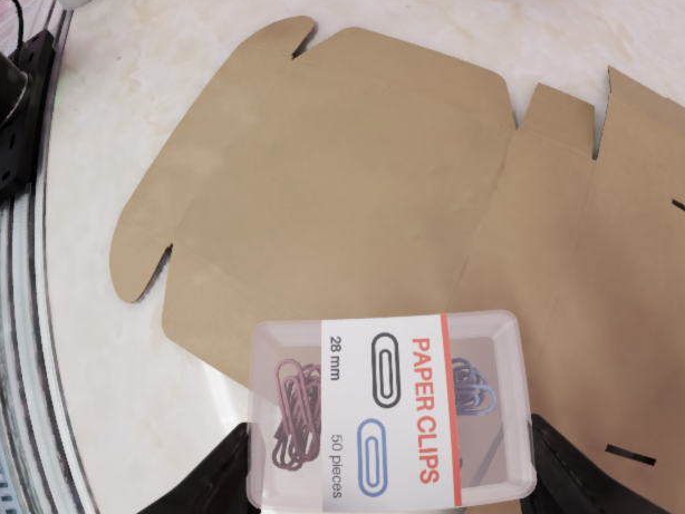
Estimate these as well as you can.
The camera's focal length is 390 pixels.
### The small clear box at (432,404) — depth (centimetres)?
Approximately 8.7 cm

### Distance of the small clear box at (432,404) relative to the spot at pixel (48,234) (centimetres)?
Approximately 28.3 cm

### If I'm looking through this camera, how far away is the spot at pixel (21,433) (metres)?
Approximately 0.196 m

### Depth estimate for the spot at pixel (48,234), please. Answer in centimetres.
Approximately 23.2 cm

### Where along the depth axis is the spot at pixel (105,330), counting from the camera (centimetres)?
Approximately 20.8 cm

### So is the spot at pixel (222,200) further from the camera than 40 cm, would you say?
No

